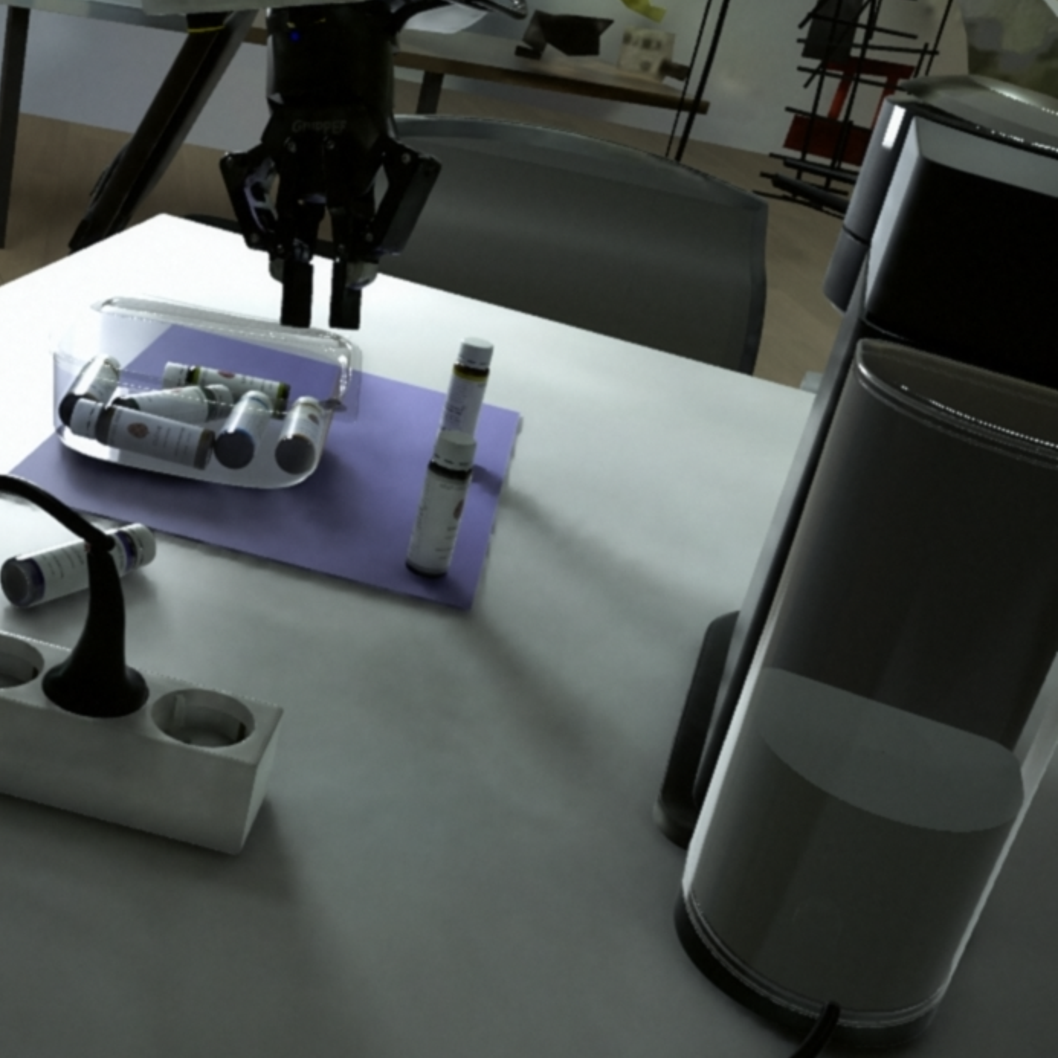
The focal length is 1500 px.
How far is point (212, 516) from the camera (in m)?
0.810
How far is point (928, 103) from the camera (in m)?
0.669
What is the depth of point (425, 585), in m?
0.791
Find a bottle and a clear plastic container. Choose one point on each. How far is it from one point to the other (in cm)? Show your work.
Bottle: pixel (437, 506), depth ≈ 78.0 cm
Clear plastic container: pixel (203, 438), depth ≈ 82.9 cm
Difference in the image plane ≈ 13.5 cm
Depth difference = 82.9 - 78.0 = 4.9 cm
Distance = sqrt(difference in the image plane^2 + depth difference^2) = sqrt(13.5^2 + 4.9^2) = 14.4 cm
